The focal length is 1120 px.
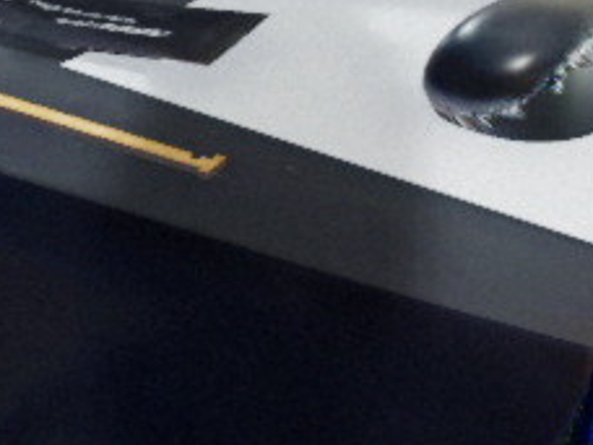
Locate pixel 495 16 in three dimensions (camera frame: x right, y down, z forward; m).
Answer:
(0.062, -0.064, 0.342)

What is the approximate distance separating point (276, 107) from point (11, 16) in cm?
10.7

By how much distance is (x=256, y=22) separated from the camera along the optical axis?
14.85 inches

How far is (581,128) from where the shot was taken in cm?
33.6

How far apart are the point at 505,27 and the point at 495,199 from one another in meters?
0.062

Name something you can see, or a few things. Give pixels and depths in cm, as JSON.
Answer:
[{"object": "black mouse", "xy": [539, 45], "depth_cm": 32.9}]

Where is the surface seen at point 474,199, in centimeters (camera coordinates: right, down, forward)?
(4.9, -0.7, 30.5)

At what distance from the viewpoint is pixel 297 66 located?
1.222 ft

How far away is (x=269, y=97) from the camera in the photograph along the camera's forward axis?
0.352 m

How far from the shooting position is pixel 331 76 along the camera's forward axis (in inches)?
14.44

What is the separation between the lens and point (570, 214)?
0.300m

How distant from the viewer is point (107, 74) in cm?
36.1

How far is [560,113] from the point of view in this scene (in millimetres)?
329
